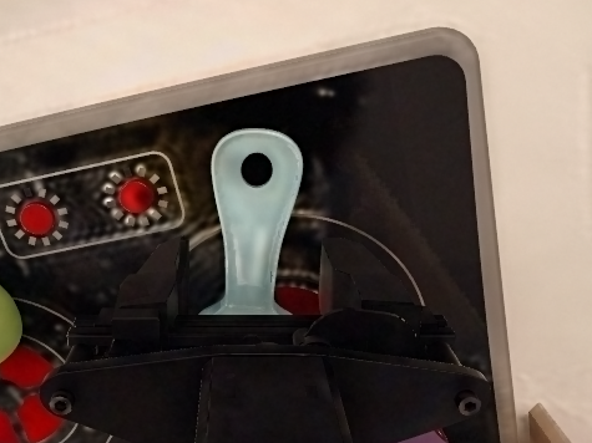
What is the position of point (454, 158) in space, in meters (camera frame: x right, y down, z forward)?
(0.054, -0.022, 0.200)

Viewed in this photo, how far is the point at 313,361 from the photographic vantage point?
12.5 cm

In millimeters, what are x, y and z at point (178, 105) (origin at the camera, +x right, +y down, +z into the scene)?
(-39, -39, 185)

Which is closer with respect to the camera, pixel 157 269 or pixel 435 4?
pixel 157 269

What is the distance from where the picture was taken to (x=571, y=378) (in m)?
0.243

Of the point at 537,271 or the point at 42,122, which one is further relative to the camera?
the point at 537,271

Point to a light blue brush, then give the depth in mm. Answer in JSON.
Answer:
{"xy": [251, 222], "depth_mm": 198}

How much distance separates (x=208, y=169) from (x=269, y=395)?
3.90 inches

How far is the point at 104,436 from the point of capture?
231 millimetres

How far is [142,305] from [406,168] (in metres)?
0.106

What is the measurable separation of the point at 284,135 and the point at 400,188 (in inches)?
1.84

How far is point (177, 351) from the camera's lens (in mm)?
126

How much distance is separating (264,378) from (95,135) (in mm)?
110

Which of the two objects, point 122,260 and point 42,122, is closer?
point 42,122

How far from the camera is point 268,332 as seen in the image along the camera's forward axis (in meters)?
0.145

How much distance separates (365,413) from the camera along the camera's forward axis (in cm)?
13.3

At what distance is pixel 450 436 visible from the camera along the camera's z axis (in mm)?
244

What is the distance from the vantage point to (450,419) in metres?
0.136
